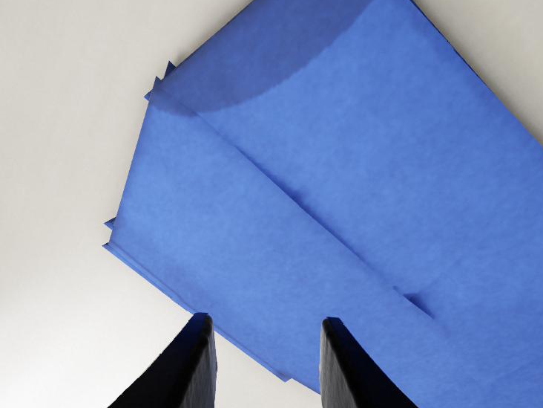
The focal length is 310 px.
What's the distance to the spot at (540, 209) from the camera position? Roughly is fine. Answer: 0.11 metres, roughly.
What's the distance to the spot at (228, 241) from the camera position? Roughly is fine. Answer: 0.14 metres, roughly.
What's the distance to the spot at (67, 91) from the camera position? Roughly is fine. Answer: 0.14 metres, roughly.
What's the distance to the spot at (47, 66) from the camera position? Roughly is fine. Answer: 0.14 metres, roughly.
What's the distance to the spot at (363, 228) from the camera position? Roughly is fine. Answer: 0.13 metres, roughly.
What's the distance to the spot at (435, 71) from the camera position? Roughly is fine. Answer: 0.10 metres, roughly.
